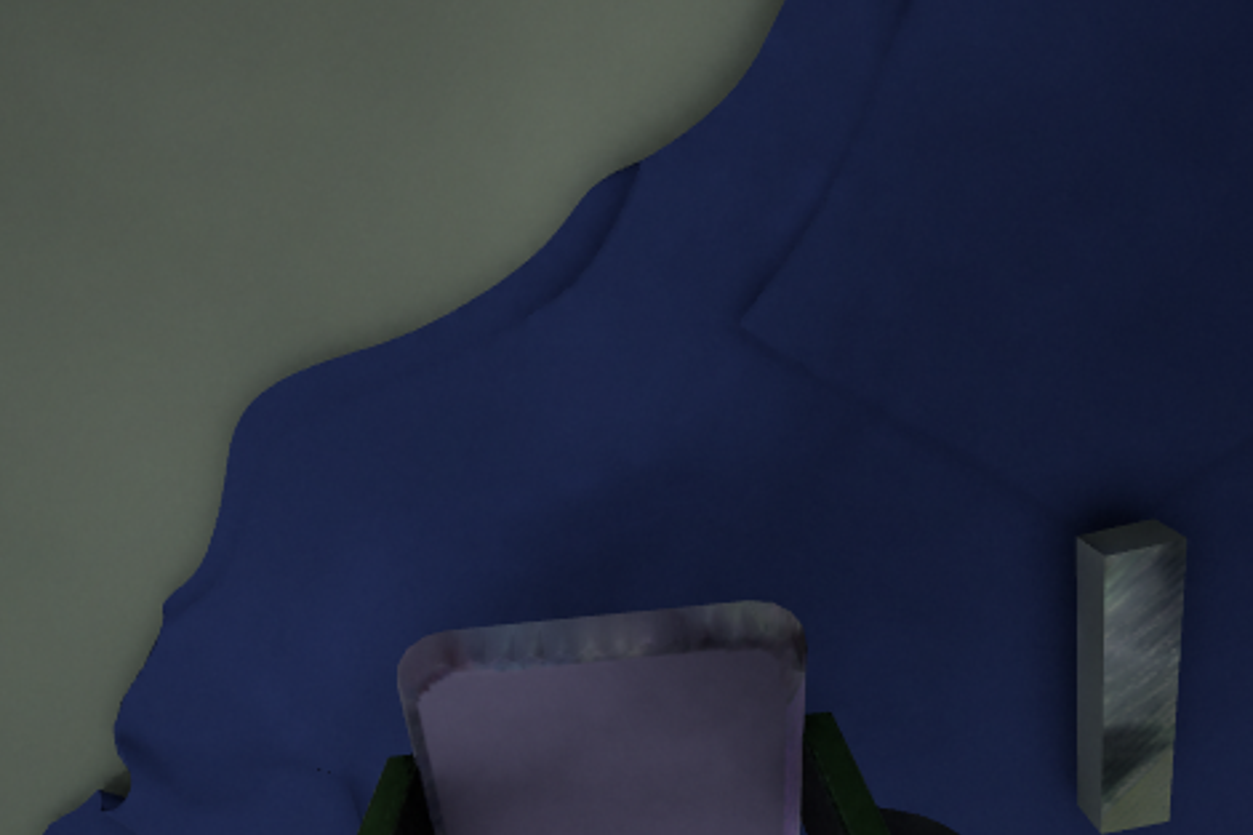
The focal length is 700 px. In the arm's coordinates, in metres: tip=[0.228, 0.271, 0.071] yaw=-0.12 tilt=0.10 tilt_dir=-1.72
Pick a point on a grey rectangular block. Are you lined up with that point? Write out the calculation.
Grey rectangular block: pixel (1123, 617)
Spot straight below the gripper: (604, 592)
Gap right in the image ~ 0.148 m
Gap up in the image ~ -0.015 m
Image right, in the arm's axes = (cos(yaw), sin(yaw)) = (cos(-0.12), sin(-0.12)) = (0.993, -0.120)
Image up, in the arm's axes = (-sin(yaw), cos(yaw)) = (0.120, 0.993)
Move = gap right * image right + gap up * image up = 0.148 * (0.993, -0.120) + (-0.015) * (0.120, 0.993) = (0.145, -0.033) m
New position = tip + move = (0.228, 0.271) + (0.145, -0.033) = (0.373, 0.238) m
Length of the move = sqrt(0.145**2 + (-0.033)**2) = 0.149 m
Lined up (within 0.02 m)? 0.149 >= 0.02, so no
